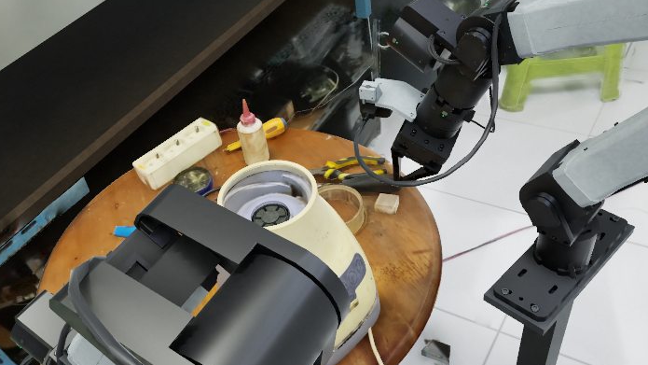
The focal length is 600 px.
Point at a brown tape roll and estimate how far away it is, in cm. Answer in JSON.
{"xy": [355, 224], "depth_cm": 85.8}
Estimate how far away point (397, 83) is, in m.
0.77
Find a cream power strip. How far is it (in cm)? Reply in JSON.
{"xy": [185, 142], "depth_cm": 103.7}
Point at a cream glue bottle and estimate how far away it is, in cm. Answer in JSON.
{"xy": [253, 141], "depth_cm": 97.0}
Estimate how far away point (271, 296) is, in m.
0.29
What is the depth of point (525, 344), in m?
0.88
